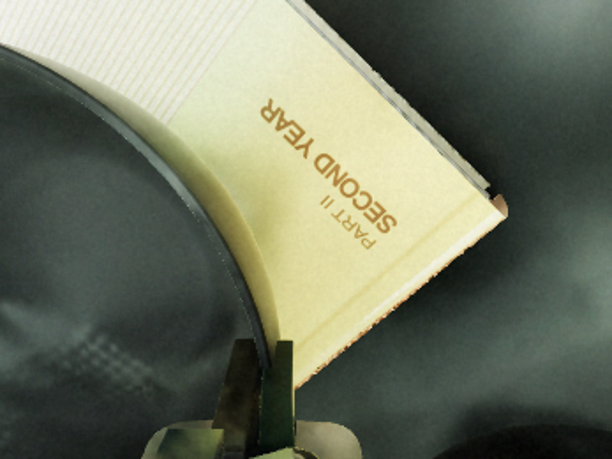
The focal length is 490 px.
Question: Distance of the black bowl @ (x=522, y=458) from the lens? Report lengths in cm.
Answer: 16.6 cm

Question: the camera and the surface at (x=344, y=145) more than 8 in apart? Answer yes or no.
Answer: No

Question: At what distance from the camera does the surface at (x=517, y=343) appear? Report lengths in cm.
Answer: 20.6 cm

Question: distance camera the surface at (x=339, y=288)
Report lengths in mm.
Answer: 171 mm

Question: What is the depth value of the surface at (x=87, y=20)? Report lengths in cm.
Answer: 16.4 cm

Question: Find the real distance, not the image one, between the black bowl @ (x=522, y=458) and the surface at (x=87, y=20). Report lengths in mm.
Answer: 208 mm

